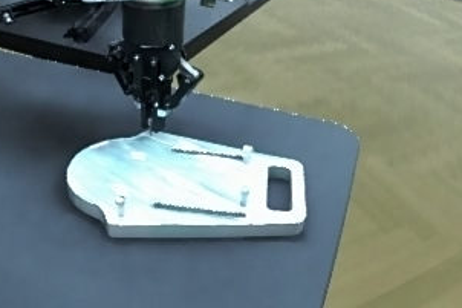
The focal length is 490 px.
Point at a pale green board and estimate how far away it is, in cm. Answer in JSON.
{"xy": [167, 204], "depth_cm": 52.6}
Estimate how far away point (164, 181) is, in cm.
55.9
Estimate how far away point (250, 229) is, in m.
0.504
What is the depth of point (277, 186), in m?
0.588
